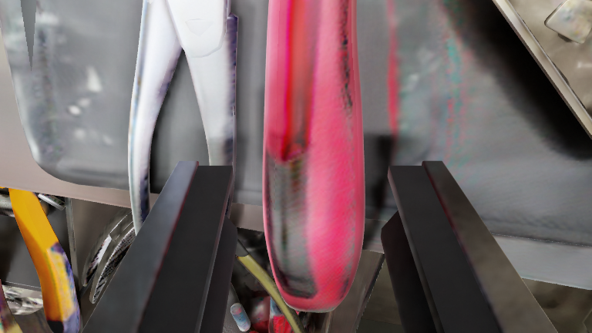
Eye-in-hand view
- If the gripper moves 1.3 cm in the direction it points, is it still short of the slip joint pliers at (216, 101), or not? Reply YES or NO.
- YES
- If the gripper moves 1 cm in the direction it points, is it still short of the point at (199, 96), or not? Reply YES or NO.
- YES
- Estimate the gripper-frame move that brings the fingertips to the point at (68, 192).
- left by 8.0 cm, down by 2.6 cm, forward by 4.5 cm
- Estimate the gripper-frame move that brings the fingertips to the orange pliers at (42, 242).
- left by 13.7 cm, down by 9.8 cm, forward by 10.7 cm
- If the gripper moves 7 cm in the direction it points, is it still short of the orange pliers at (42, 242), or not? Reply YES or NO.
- YES
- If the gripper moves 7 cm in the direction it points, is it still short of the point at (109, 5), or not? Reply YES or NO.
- NO
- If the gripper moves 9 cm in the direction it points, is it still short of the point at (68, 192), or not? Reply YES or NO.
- NO
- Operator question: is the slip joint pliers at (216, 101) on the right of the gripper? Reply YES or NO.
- NO
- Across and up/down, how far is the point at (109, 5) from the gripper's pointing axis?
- left by 5.1 cm, up by 3.6 cm
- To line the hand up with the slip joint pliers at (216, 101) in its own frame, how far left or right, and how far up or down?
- left by 2.4 cm, up by 1.4 cm
